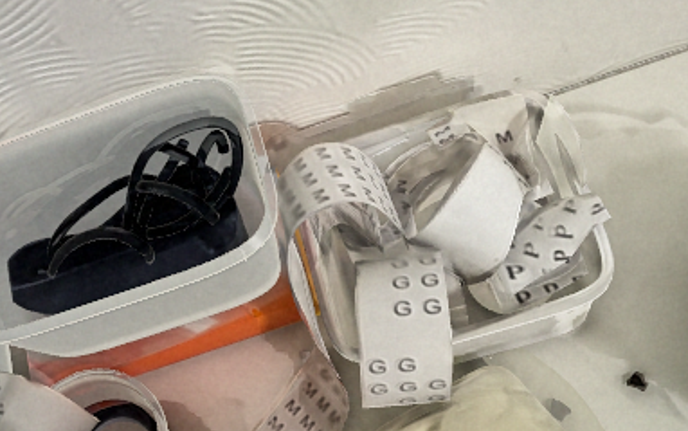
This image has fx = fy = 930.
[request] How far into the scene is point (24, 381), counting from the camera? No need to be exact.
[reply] 53 centimeters.
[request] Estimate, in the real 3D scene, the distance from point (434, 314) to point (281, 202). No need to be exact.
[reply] 10 centimeters or so.
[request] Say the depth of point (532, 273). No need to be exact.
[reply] That's 50 centimeters.
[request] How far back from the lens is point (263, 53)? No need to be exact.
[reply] 50 centimeters from the camera.
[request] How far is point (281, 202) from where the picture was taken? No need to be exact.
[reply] 50 centimeters.
